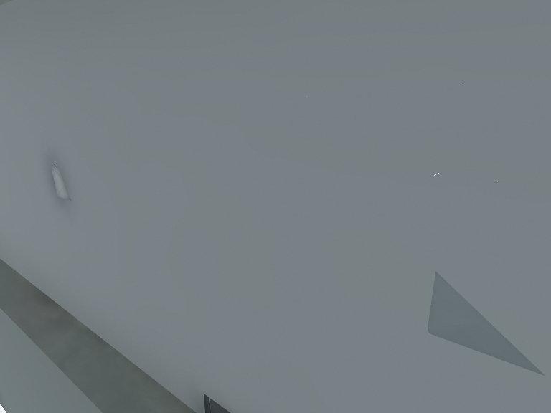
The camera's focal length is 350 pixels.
camera-to-spot at (12, 47) distance	66 cm
sensor-to-spot at (328, 226) distance	34 cm
the spot at (387, 335) to the spot at (12, 47) dist	80 cm
camera depth of the spot at (523, 249)	24 cm
the spot at (387, 335) z-depth	33 cm
depth reading for the spot at (363, 185)	30 cm
true distance the spot at (363, 185) to the spot at (328, 226)	6 cm
